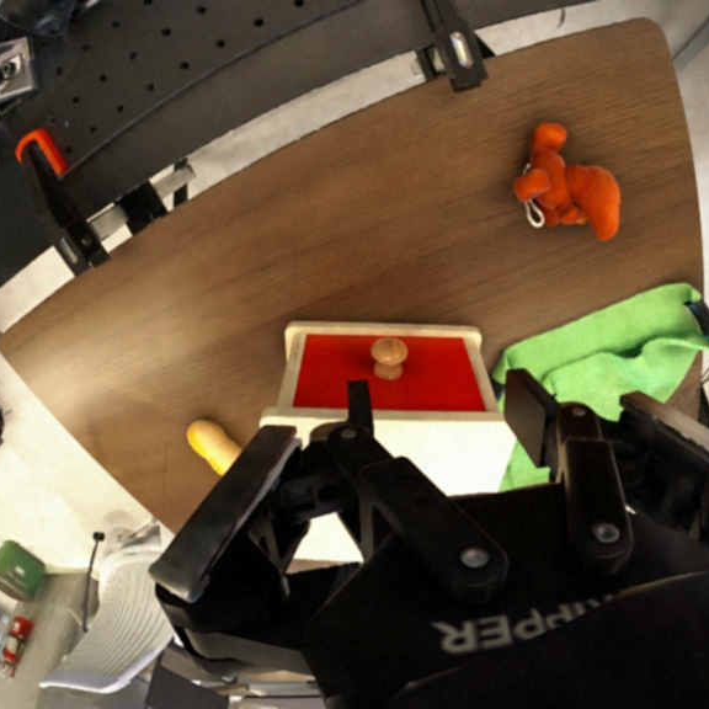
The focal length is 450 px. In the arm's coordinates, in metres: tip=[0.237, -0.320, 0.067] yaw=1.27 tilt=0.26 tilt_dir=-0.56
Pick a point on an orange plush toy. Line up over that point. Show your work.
Orange plush toy: at (596, 197)
Where the gripper would land: (405, 244)
Offset right in the image: about 0.117 m
Offset up in the image: about 0.045 m
Image right, in the arm's axes = (cos(yaw), sin(yaw)) = (cos(1.27), sin(1.27)) = (0.296, 0.955)
Image up, in the arm's axes = (-sin(yaw), cos(yaw)) = (-0.955, 0.296)
Move = offset right * image right + offset up * image up = 0.117 * (0.296, 0.955) + 0.045 * (-0.955, 0.296) = (-0.008, 0.125) m
Goal = tip + move = (0.237, -0.320) + (-0.008, 0.125) = (0.229, -0.195) m
Length of the move = sqrt((-0.008)^2 + 0.125^2) = 0.125 m
Already lined up (within 0.02 m)? 0.125 >= 0.02, so no
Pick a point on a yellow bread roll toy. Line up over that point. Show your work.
Yellow bread roll toy: at (220, 456)
Where the gripper would land: (405, 244)
Offset right in the image: about -0.166 m
Offset up in the image: about -0.180 m
Image right, in the arm's axes = (cos(yaw), sin(yaw)) = (cos(1.27), sin(1.27)) = (0.296, 0.955)
Image up, in the arm's axes = (-sin(yaw), cos(yaw)) = (-0.955, 0.296)
Move = offset right * image right + offset up * image up = -0.166 * (0.296, 0.955) + (-0.180) * (-0.955, 0.296) = (0.123, -0.212) m
Goal = tip + move = (0.237, -0.320) + (0.123, -0.212) = (0.360, -0.532) m
Length of the move = sqrt(0.123^2 + (-0.212)^2) = 0.245 m
Already lined up (within 0.02 m)? 0.245 >= 0.02, so no
